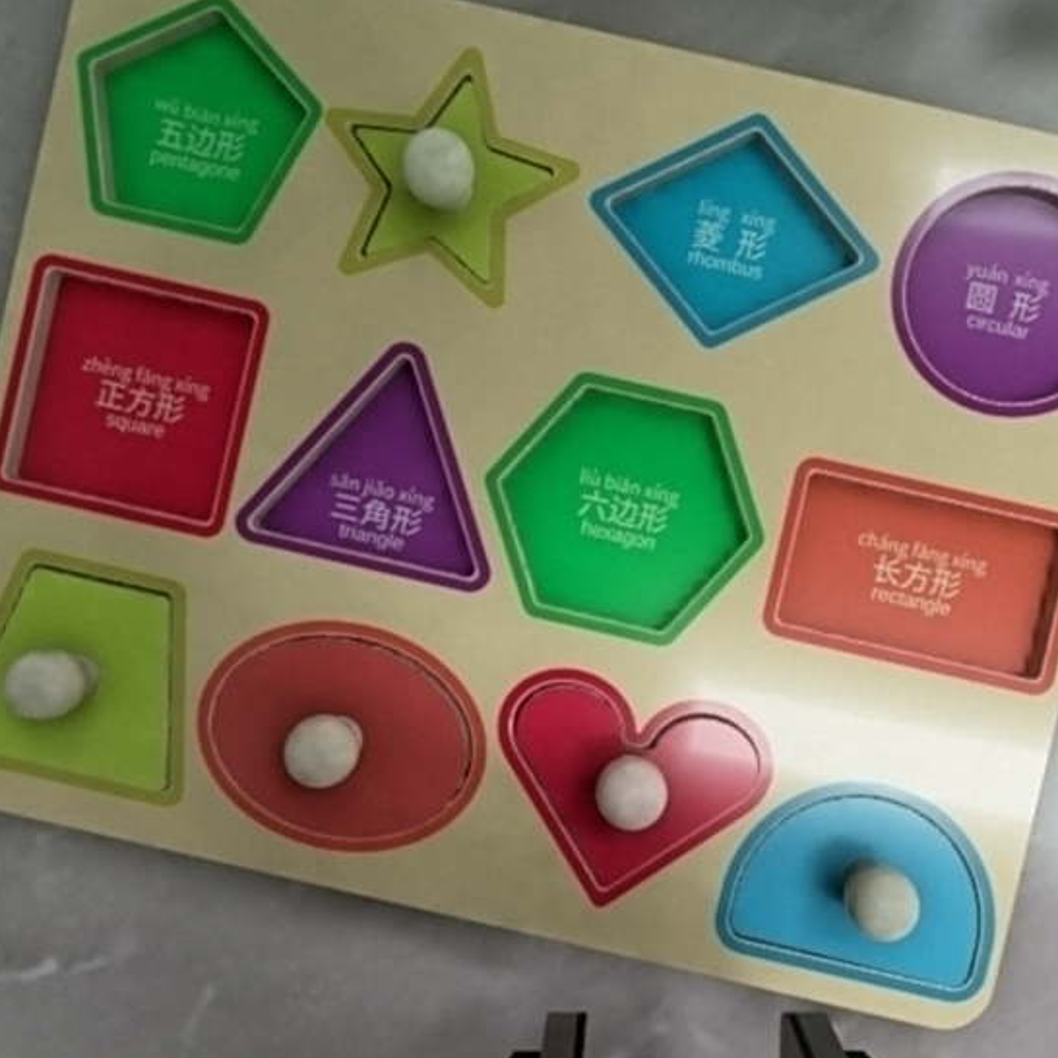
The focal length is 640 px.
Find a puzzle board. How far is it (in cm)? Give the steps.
Pixel: (237, 419)
Edges: (438, 912), (640, 40)
Apparent size = √((640 − 438)² + (912 − 40)²) = 895 px
Real size ≈ 17.9 cm
Distance from the camera = focal length × real size / apparent size = 640 × 17.9 / 895 = 12.8 cm
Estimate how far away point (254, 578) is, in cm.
12.9
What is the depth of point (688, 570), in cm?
13.1
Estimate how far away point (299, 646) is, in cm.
12.9
